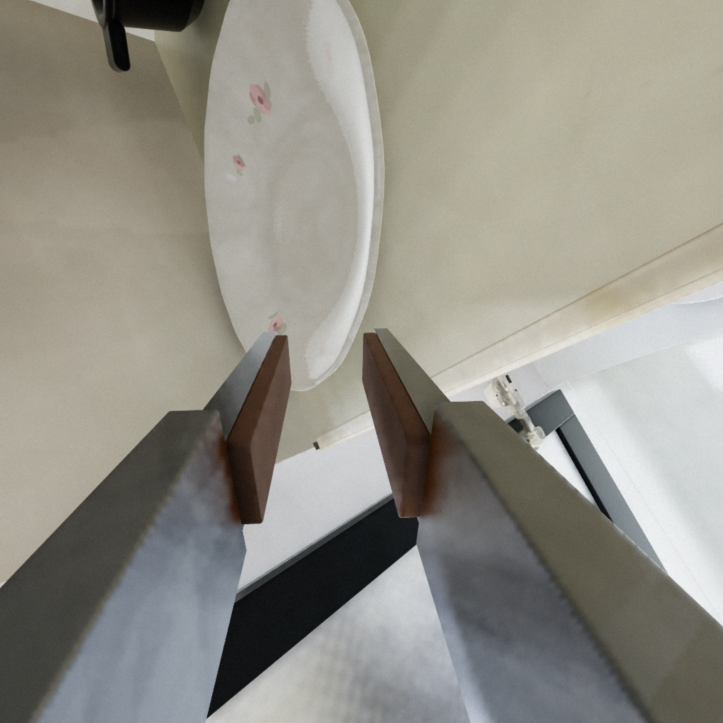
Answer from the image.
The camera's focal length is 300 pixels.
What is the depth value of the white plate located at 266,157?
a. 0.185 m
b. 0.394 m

a

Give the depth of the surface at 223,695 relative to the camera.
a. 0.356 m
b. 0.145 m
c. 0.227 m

b

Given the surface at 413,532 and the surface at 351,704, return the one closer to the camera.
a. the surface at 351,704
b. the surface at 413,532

a

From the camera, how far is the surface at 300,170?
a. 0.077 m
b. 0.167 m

b

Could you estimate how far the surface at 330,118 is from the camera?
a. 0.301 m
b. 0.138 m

b

